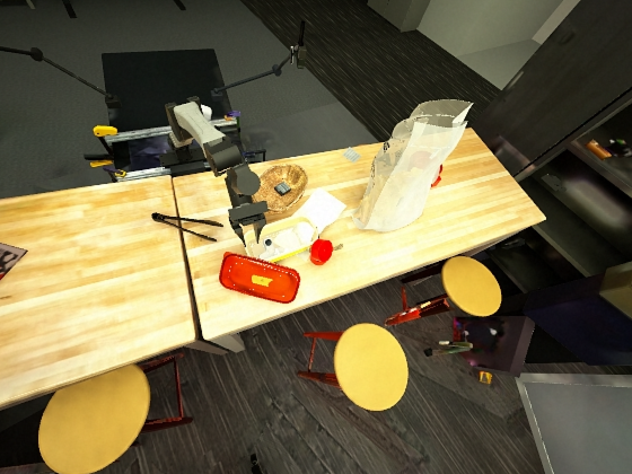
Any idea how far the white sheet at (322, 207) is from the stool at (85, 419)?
106.0 centimeters.
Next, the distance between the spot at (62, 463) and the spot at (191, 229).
79.3 centimeters.
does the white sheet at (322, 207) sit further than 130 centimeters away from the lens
No.
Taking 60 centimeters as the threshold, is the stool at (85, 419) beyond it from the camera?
Yes.
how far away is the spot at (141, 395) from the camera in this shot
80.1 centimeters.
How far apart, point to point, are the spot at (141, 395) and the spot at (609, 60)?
218.7 centimeters.
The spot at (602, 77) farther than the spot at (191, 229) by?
29.6 centimeters.
